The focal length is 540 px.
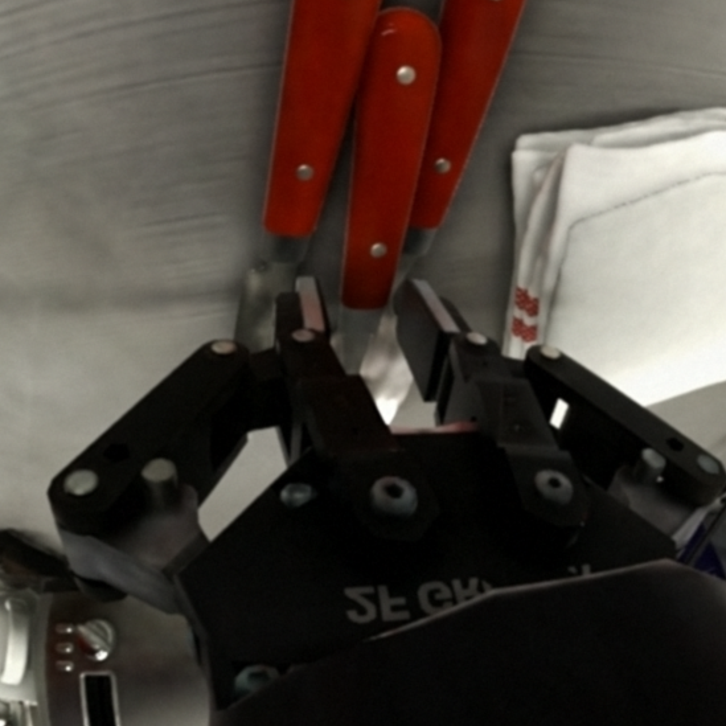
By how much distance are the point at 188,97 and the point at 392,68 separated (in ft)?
0.168

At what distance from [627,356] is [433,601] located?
0.576 ft

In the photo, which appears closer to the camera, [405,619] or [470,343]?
[405,619]

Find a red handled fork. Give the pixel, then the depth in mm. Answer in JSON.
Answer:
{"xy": [396, 46], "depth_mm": 112}

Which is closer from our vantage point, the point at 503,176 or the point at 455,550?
the point at 455,550

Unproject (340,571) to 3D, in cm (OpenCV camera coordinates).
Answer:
(-0.2, 2.9, 7.3)

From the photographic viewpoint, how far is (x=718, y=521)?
39.8cm

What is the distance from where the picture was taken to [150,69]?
111 millimetres

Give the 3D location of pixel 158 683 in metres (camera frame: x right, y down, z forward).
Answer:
(-0.131, 0.228, 0.316)

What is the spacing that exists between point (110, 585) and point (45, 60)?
0.119 meters

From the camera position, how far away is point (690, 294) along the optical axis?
0.183 m

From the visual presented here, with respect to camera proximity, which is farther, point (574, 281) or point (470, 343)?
point (574, 281)

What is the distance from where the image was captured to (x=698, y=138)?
0.419 ft

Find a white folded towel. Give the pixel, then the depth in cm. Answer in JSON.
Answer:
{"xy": [689, 199], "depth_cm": 14.1}

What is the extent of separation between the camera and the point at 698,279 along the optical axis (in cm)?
17.6

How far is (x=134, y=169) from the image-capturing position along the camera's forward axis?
0.132 meters

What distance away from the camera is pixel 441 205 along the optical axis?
0.153 meters

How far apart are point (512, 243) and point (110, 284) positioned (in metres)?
0.139

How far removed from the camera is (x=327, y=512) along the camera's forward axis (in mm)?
82
